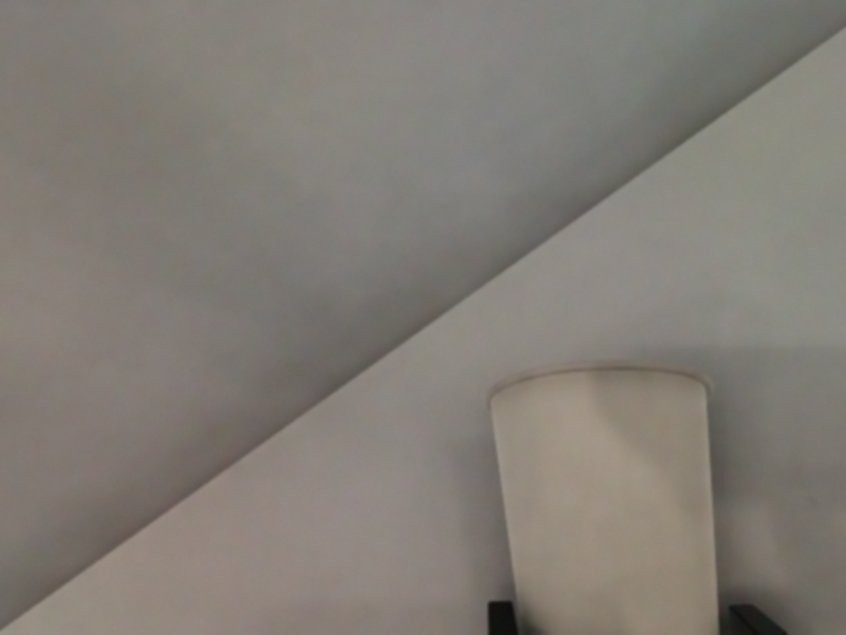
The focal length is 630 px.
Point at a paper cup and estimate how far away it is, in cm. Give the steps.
Location: (641, 424)
Endpoints: (503, 501), (712, 496)
Size in the image = sqrt((712 - 503)^2 + (501 - 496)^2) = 209 px
Physical size: about 5.7 cm
Depth = focal length * physical size / size in the image = 630 * 5.7 / 209 = 17.2 cm
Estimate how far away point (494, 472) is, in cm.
24.4
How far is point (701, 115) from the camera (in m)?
0.298
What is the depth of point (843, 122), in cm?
25.1
